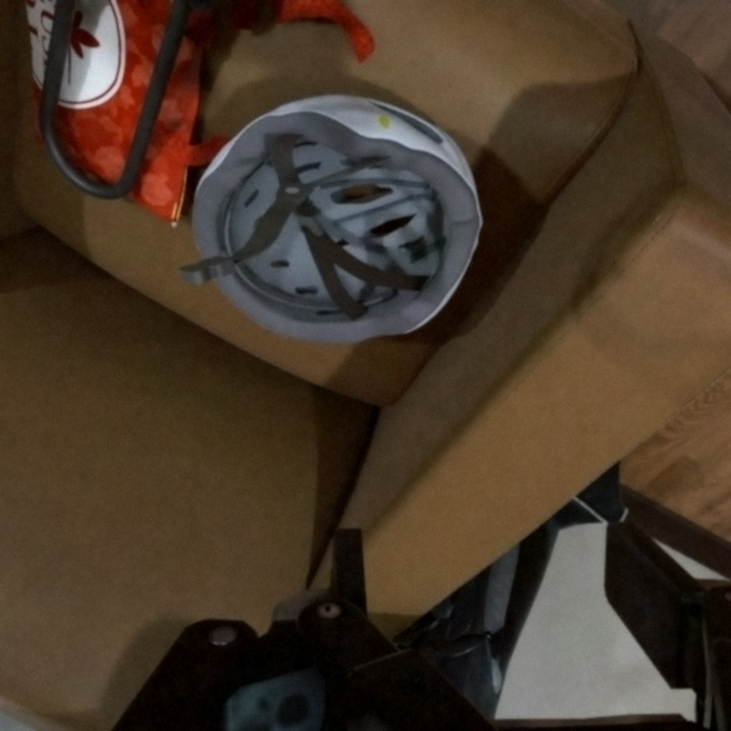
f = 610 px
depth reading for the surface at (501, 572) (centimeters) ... 74.6
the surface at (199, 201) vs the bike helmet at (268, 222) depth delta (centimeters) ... 13.2
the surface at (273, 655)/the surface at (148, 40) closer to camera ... surface at (273, 655)
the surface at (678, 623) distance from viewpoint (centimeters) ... 12.2
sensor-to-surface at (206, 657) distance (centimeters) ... 9.9
